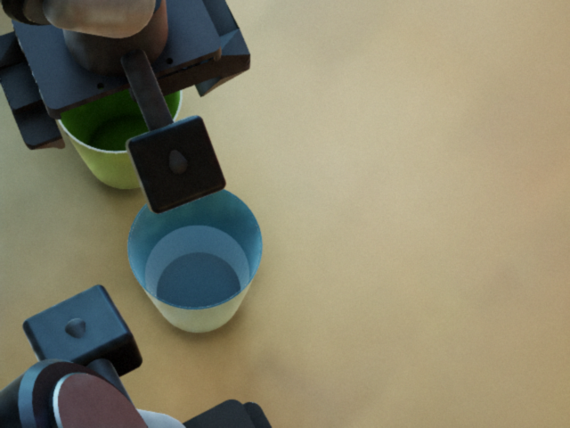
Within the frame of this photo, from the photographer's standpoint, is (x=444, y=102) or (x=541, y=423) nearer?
(x=541, y=423)

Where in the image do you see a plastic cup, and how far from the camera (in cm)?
(205, 284), 86.0 cm

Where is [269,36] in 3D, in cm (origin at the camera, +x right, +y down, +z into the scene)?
(-1.1, -12.1, 96.7)

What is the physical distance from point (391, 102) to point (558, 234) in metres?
0.141

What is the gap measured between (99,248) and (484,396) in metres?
0.260

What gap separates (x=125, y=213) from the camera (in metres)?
0.915

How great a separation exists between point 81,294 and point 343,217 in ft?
0.985

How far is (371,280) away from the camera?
2.963 feet

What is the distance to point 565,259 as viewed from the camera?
0.913 metres

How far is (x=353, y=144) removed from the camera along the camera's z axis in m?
0.938

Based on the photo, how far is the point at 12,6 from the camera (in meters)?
0.669

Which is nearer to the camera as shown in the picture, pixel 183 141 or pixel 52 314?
pixel 52 314

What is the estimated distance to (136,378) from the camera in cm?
87.4

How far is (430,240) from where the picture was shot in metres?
0.915

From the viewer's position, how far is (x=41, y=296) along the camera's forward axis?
0.892m

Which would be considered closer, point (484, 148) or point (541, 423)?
point (541, 423)

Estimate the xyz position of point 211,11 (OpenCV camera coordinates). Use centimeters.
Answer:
(-4.2, -11.6, 81.1)

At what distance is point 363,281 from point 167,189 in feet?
0.677
